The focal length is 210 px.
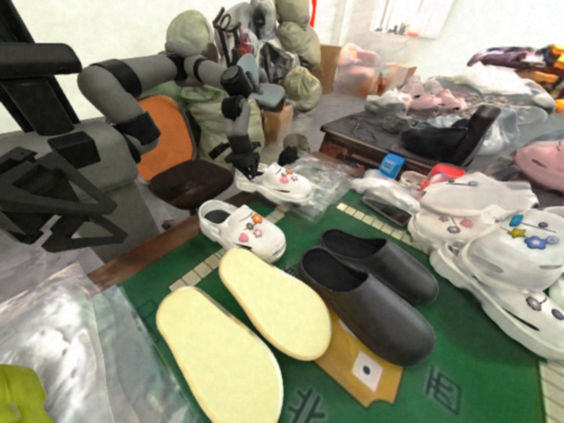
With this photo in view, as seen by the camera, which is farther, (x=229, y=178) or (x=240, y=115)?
(x=229, y=178)

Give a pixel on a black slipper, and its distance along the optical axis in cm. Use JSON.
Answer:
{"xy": [383, 334], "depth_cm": 36.9}

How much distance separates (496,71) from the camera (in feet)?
4.752

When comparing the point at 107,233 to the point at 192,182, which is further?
the point at 192,182

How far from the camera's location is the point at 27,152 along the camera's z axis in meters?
0.211

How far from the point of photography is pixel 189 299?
0.363 m

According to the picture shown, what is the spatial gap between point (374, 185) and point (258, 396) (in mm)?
689

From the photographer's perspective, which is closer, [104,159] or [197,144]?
[104,159]

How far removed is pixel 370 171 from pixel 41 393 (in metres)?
0.964

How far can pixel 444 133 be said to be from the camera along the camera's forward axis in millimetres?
783

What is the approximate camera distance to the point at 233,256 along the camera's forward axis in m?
0.412

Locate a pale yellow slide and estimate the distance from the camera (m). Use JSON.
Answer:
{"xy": [216, 369], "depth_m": 0.317}

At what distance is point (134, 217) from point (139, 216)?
1.3cm

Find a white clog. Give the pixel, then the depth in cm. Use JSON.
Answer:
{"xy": [286, 188], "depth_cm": 58.8}

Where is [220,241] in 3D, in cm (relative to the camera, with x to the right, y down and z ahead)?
(-15.6, 7.5, 53.1)

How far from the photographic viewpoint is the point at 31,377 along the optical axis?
0.923ft

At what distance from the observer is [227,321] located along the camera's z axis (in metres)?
0.359

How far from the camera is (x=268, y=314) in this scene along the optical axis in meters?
0.372

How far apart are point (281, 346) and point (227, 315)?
105 mm

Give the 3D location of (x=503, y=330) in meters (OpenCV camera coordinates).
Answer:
(0.464, 0.248, 0.435)
